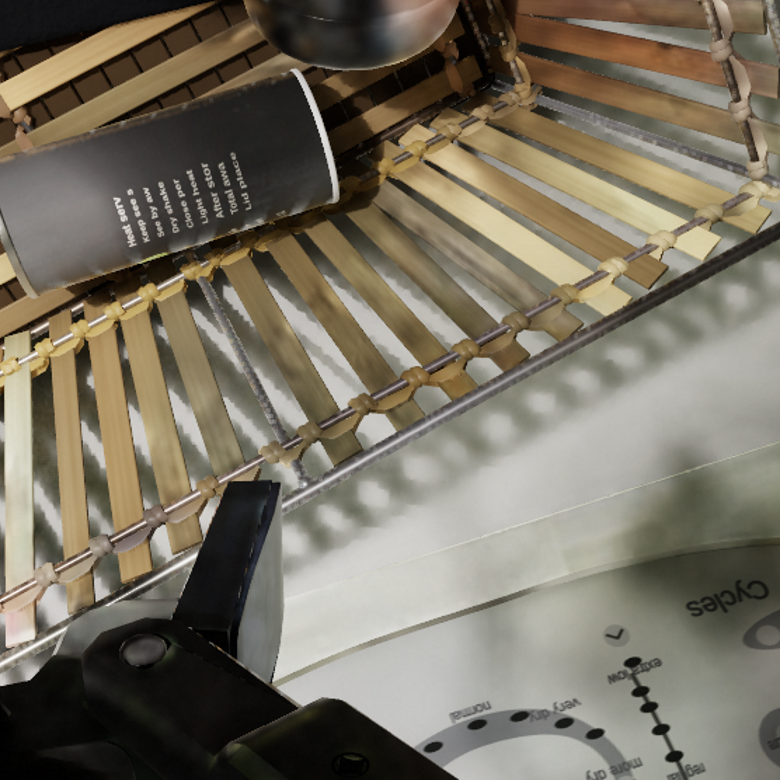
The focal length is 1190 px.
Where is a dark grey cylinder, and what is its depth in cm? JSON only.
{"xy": [84, 202], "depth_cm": 32.2}
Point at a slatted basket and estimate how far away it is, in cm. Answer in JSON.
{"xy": [13, 89], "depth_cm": 34.1}
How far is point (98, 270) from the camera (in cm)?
33.6
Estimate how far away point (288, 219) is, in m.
0.368
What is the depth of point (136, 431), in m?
0.405
